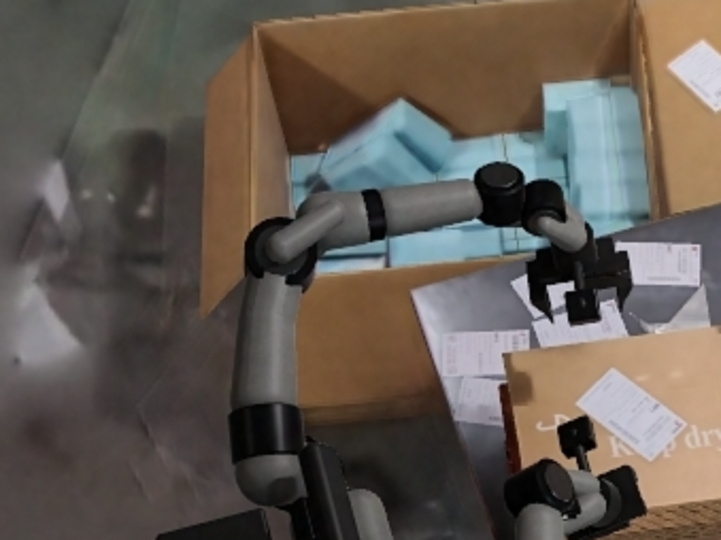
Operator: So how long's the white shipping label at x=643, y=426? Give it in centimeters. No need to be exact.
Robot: roughly 13 cm
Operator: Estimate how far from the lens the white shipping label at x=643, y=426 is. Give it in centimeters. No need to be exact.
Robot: roughly 244 cm
